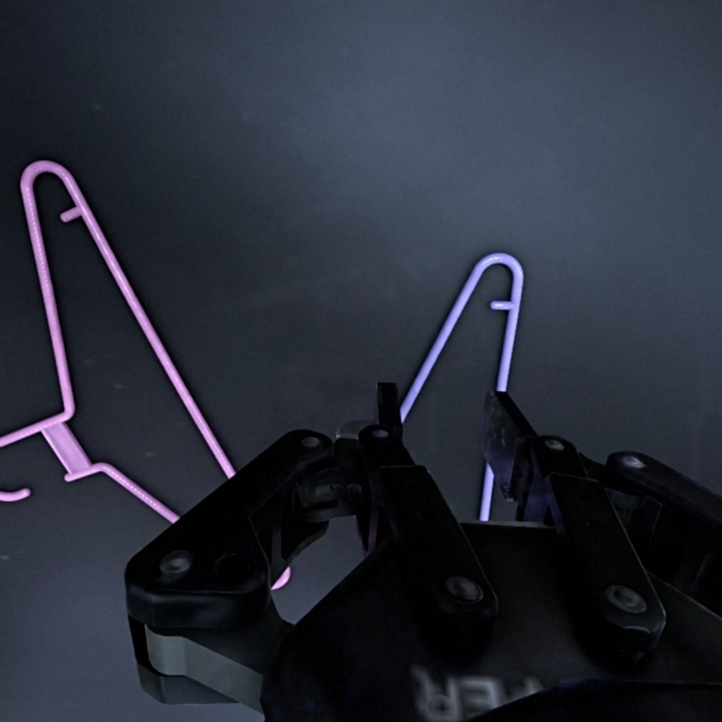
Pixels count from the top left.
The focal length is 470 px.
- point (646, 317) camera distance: 362 mm
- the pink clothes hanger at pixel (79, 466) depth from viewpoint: 388 mm
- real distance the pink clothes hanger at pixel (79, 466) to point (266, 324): 199 mm
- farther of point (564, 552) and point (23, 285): point (23, 285)
